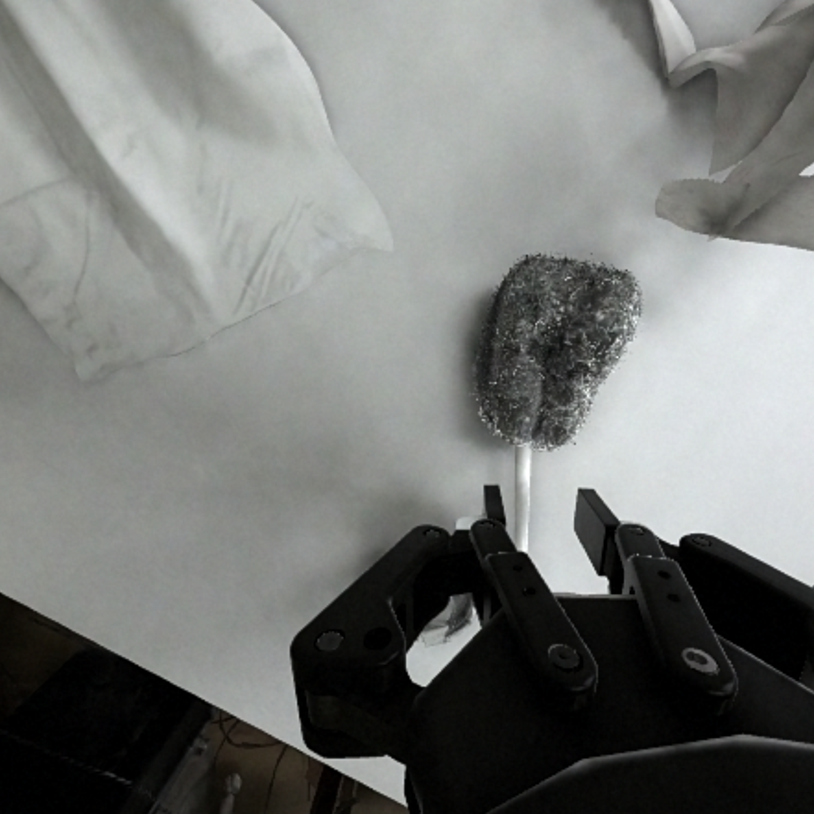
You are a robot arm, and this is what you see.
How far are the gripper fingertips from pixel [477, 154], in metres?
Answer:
about 0.177 metres
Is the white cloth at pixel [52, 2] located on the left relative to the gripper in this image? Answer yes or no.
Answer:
yes
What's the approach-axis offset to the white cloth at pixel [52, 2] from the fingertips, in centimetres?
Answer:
about 5.0 centimetres
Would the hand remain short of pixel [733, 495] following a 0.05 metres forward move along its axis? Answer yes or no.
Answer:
yes
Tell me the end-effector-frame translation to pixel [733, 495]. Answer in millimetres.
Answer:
145 millimetres to the right, then 26 millimetres down, then 71 millimetres forward
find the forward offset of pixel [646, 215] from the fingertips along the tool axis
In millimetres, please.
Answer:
about 61 millimetres
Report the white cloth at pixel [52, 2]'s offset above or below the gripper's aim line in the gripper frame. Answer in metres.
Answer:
0.219 metres up
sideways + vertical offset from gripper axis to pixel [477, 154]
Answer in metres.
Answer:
0.029 metres to the left, then 0.164 metres up
